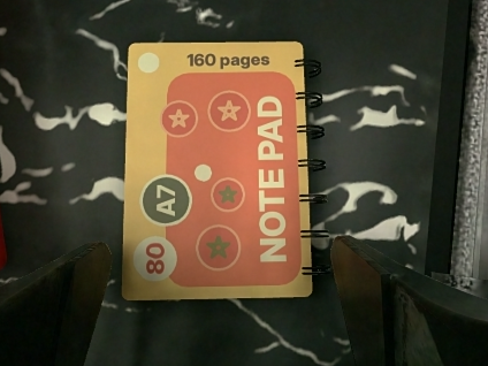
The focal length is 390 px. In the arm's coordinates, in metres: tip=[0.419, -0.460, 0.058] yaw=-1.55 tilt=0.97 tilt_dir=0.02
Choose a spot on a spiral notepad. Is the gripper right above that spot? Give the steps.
Spiral notepad: pixel (211, 189)
Where the gripper would land: (222, 233)
Offset right in the image ≈ -0.005 m
Offset up in the image ≈ 0.017 m
Image right, in the arm's axes = (cos(yaw), sin(yaw)) = (cos(-1.55), sin(-1.55)) = (0.021, -1.000)
Image up, in the arm's axes = (-sin(yaw), cos(yaw)) = (1.000, 0.021)
Move = offset right * image right + offset up * image up = -0.005 * (0.021, -1.000) + 0.017 * (1.000, 0.021) = (0.017, 0.005) m
Target = tip + move = (0.419, -0.460) + (0.017, 0.005) = (0.436, -0.455) m
Length of the move = sqrt(0.017^2 + 0.005^2) = 0.018 m
Lined up (within 0.02 m)? 0.018 < 0.02, so yes
